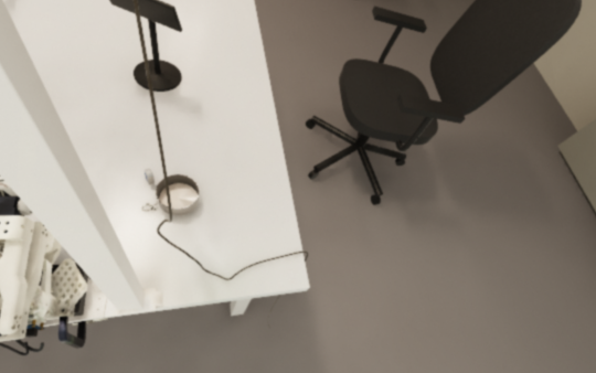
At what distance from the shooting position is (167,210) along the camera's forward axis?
0.633 meters

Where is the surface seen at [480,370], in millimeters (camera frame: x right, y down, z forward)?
(817, 820, 1402)

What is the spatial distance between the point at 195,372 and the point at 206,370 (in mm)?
37

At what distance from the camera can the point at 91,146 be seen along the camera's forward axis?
2.244 feet

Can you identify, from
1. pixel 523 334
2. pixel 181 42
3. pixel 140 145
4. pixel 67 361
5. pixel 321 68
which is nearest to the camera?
pixel 140 145

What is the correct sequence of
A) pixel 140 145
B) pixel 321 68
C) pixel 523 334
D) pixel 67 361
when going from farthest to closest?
pixel 321 68 → pixel 523 334 → pixel 67 361 → pixel 140 145

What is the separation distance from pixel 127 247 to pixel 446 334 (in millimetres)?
1428

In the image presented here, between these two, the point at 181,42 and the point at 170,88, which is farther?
the point at 181,42

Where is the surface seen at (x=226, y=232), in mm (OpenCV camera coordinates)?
(-143, 92, 656)

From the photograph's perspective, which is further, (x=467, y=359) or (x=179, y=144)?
(x=467, y=359)

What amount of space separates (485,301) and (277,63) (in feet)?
6.146

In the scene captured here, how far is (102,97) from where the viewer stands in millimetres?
755

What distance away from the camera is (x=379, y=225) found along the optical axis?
1683mm

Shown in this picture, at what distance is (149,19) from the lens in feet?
2.272

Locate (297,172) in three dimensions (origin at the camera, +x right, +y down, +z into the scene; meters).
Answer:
(-0.001, -0.074, 1.733)

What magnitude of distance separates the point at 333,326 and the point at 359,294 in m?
0.192

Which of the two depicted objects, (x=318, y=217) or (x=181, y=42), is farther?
(x=318, y=217)

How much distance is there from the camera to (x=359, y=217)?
167.7 cm

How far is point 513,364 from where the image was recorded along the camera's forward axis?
57.25 inches

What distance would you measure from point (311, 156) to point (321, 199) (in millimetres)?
280

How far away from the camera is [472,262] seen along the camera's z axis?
1.710m

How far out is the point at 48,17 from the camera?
2.773ft

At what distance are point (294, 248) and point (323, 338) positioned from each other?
81.5 cm
